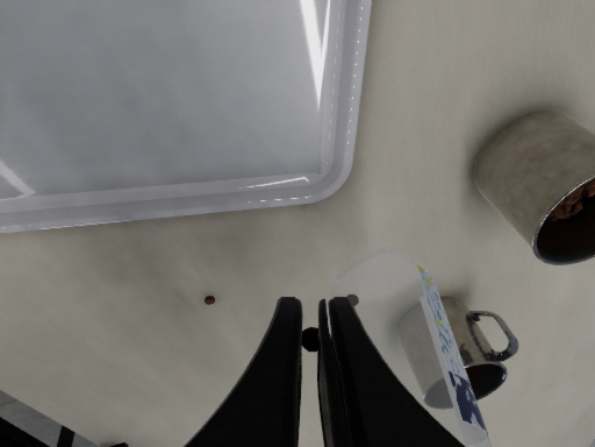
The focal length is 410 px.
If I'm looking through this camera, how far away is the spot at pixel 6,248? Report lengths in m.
0.284
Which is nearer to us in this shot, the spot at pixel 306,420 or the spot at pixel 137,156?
spot at pixel 137,156
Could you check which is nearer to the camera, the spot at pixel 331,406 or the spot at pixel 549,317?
spot at pixel 331,406
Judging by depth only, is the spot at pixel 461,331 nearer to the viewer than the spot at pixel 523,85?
No.
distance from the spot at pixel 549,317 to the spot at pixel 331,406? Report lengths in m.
0.506
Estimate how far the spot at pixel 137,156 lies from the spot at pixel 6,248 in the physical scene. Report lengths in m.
0.124
